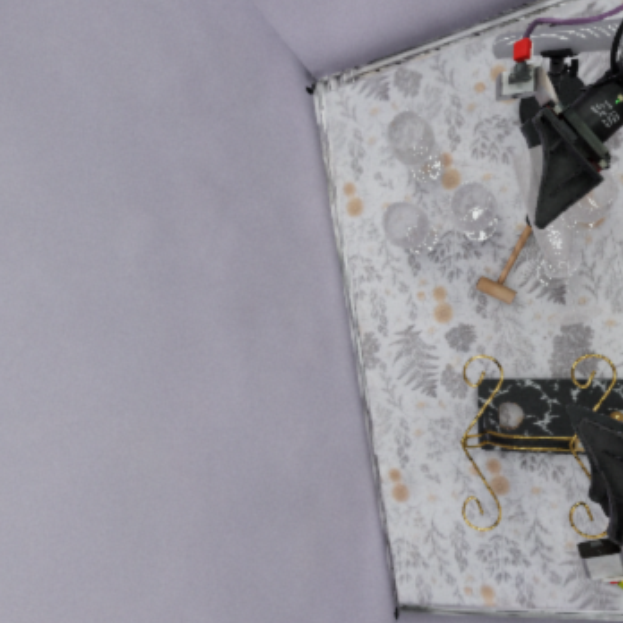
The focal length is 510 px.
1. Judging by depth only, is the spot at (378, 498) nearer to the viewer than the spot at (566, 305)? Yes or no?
No
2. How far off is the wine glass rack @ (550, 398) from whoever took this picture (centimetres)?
About 90.2 cm
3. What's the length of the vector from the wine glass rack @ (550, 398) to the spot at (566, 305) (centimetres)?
About 17.6 cm
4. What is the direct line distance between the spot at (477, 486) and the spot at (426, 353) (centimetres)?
About 28.5 cm
